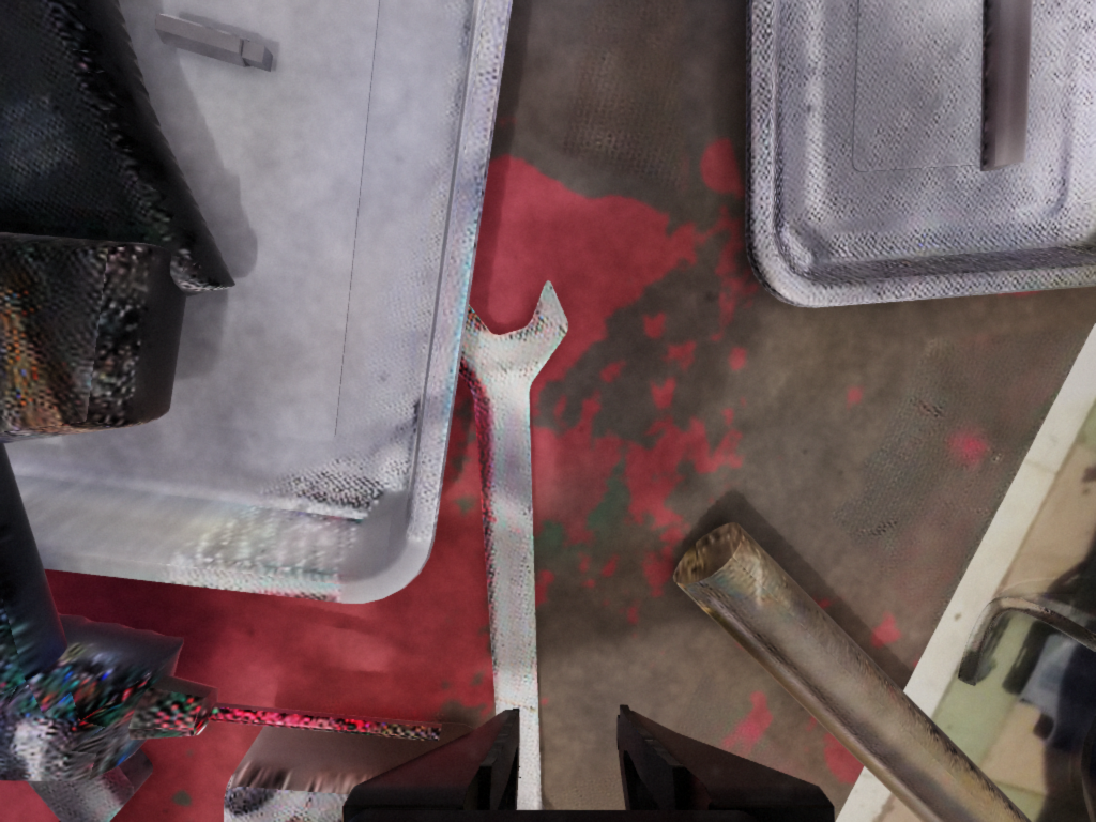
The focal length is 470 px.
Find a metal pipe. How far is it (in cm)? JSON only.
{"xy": [946, 785], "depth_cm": 24.1}
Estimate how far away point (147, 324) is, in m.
0.171
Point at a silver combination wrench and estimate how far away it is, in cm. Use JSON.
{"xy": [515, 678], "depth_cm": 24.3}
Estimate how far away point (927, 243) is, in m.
0.227
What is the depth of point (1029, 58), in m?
0.204
